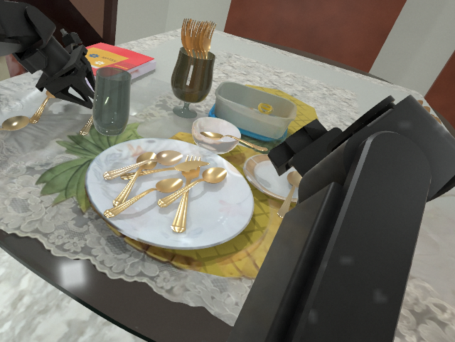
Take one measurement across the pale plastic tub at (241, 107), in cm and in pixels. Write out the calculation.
Real span ~ 17.1 cm
Edges: (216, 97), (290, 122)
Apparent span = sqrt((290 - 216)**2 + (122 - 97)**2) = 78 px
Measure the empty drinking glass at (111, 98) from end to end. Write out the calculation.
Real span ~ 12.5 cm
Edges: (109, 135), (113, 67)
Apparent span = sqrt((113 - 109)**2 + (135 - 67)**2) = 68 px
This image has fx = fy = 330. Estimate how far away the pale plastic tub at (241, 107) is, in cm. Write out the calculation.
Distance from the camera = focal length * real span / apparent span = 330 * 17.1 / 78 = 72.3 cm
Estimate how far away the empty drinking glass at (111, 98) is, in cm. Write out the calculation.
Distance from the camera = focal length * real span / apparent span = 330 * 12.5 / 68 = 60.7 cm
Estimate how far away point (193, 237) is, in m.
0.451
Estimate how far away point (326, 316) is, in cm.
14.8
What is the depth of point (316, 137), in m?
0.361
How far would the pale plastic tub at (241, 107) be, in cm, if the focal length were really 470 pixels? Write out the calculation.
Distance from the camera = focal length * real span / apparent span = 470 * 17.1 / 78 = 103.0 cm
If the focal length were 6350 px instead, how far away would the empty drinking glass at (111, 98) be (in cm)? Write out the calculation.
Distance from the camera = focal length * real span / apparent span = 6350 * 12.5 / 68 = 1167.3 cm
